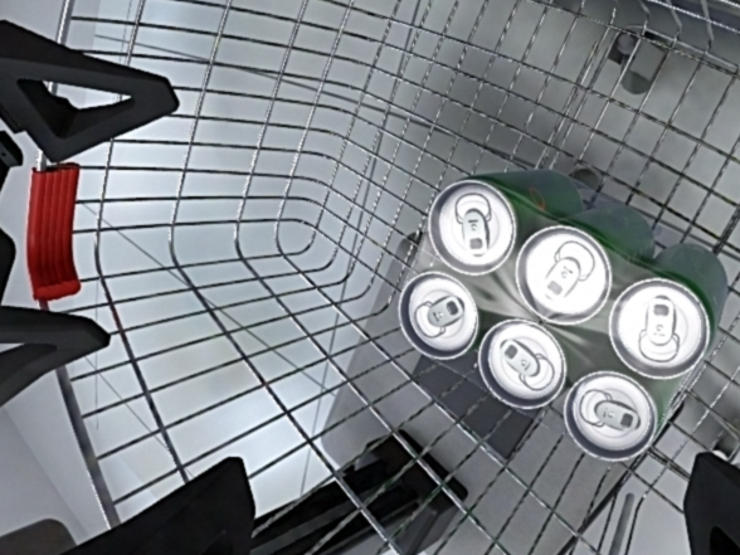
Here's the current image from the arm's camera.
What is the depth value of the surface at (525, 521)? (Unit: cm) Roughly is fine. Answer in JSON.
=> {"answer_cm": 85}
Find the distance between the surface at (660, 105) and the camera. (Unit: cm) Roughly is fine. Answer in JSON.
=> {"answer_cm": 85}
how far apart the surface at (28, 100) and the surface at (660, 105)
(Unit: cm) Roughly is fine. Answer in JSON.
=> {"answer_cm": 86}
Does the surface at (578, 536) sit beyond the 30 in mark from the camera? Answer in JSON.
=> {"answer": false}
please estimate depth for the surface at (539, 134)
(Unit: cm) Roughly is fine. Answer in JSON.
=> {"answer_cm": 99}
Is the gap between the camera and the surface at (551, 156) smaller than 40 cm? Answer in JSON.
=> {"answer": false}
